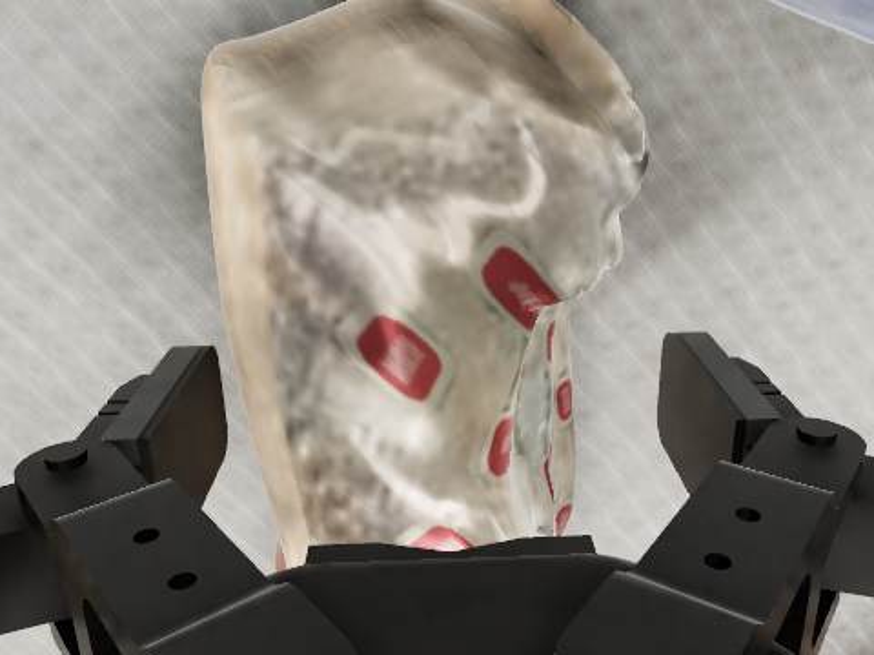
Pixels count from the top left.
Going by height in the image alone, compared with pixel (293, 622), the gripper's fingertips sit higher.
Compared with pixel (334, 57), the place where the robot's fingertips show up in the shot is lower.
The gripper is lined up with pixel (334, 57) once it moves 1.8 cm left and 5.7 cm up.
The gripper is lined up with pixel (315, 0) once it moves 2.5 cm left and 6.6 cm up.
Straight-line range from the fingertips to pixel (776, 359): 10.0 cm.
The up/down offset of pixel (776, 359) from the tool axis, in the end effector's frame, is 1.8 cm down.
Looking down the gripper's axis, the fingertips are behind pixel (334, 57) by 1.1 cm.
